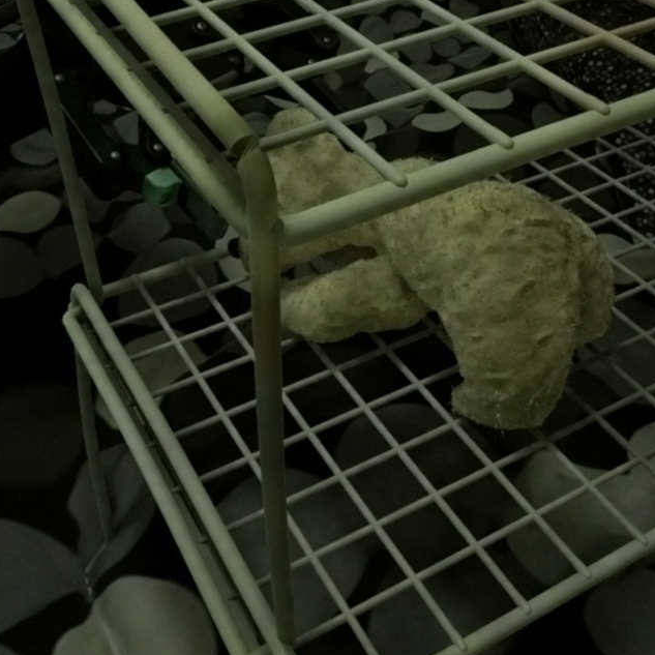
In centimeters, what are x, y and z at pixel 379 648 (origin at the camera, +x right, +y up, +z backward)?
(2.7, -16.2, -49.2)

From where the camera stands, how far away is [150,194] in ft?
1.379

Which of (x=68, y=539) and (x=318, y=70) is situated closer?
(x=318, y=70)

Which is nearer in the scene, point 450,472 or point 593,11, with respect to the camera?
point 450,472

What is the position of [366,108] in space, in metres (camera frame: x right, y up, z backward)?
(0.009, 0.050, -0.211)

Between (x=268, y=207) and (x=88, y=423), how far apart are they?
344mm

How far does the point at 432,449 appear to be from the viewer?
56.5 centimetres

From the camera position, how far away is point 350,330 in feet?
1.332

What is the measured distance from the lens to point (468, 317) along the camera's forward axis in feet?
1.171

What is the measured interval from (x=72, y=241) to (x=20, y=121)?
0.207 meters

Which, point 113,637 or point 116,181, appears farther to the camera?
point 113,637

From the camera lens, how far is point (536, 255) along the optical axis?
0.354 m

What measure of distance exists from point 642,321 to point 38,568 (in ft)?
1.380

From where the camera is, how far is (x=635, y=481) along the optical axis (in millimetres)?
563

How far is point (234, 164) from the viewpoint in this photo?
0.792 meters

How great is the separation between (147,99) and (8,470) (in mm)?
393

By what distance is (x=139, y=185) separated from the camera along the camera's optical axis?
1.388 ft
